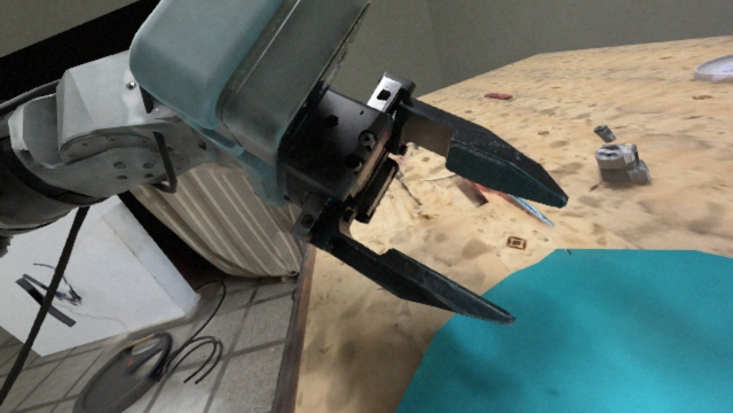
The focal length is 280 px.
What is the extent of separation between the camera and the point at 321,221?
114 millimetres

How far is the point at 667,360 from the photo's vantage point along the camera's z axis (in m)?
0.117

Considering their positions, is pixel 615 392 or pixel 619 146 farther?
pixel 619 146

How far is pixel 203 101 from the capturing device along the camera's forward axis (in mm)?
50

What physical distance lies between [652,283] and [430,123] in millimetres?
146

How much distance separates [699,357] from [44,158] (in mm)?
314

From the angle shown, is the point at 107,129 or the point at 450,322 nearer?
the point at 107,129

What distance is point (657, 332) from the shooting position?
127mm

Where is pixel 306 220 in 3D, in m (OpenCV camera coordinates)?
(-0.024, 0.006, 0.111)

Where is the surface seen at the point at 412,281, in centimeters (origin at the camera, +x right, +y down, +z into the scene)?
(1.7, 2.7, 10.3)

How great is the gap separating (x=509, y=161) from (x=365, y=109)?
5.8 centimetres

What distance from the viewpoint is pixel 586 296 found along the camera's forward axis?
0.500 feet

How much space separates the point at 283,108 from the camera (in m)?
0.054

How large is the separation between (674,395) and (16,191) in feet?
1.031

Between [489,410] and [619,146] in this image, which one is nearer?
[489,410]

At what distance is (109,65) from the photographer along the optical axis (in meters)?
0.142

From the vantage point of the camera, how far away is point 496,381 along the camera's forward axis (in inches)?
5.17
